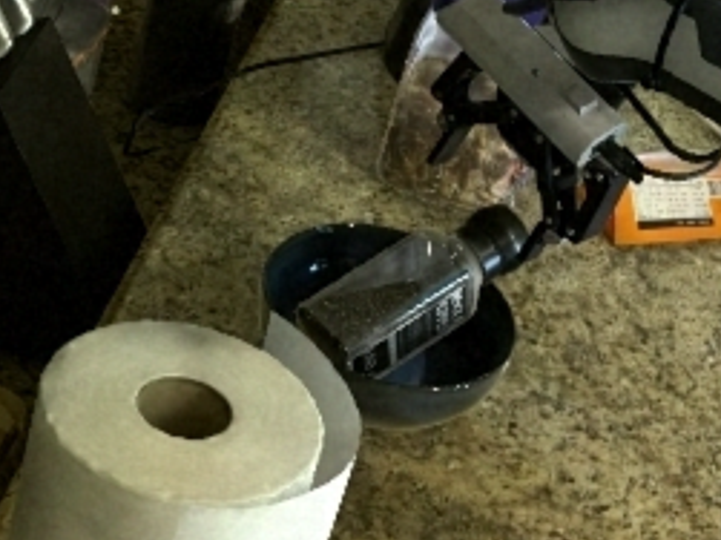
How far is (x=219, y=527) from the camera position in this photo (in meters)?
1.09

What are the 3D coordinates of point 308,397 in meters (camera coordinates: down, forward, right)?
(0.064, 1.161, -0.026)

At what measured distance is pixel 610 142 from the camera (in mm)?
1404

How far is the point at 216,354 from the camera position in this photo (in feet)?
3.85

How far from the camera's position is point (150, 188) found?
78.18 inches

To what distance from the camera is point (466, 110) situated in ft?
5.09

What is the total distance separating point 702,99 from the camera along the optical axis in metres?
1.25

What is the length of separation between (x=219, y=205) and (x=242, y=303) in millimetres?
122

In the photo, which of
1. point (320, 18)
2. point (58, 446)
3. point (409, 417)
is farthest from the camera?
point (320, 18)

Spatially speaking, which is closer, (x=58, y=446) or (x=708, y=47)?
(x=58, y=446)

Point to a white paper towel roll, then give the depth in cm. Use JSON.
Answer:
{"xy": [225, 486], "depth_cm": 109.3}

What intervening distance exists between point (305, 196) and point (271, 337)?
0.61 m

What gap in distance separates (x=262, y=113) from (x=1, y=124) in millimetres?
312

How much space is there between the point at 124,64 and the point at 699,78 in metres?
0.98

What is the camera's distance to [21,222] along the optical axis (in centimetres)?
169.5

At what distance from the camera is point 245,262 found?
173.5 cm

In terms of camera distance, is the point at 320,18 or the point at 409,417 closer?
the point at 409,417

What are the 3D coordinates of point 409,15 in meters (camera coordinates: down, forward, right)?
(-0.220, 1.993, 0.042)
